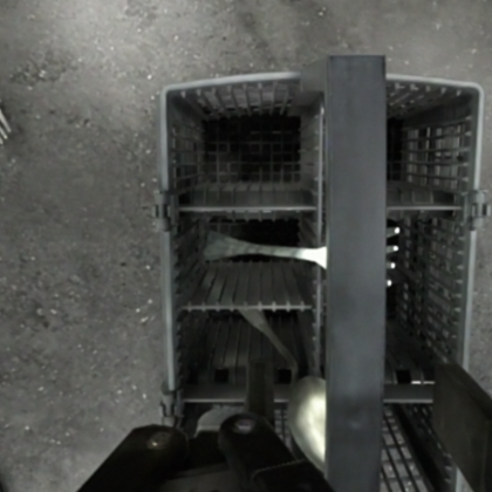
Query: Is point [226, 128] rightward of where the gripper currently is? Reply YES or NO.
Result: NO
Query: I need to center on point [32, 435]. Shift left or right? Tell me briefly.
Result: Relative to my fingers, point [32, 435] is on my left.
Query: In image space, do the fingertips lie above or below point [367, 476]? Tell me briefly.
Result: In the 2D image, the fingertips are above point [367, 476].
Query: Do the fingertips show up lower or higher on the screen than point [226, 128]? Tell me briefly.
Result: The fingertips are lower in the photo.
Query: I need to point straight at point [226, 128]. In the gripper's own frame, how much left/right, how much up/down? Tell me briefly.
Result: It's 5 cm to the left and 9 cm up.
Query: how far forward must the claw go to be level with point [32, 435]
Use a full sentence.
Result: The approach depth from the fingertips to point [32, 435] is about 20 cm.
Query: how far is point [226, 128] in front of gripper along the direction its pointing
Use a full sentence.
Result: To be level with point [226, 128], the gripper must still advance 20 cm.
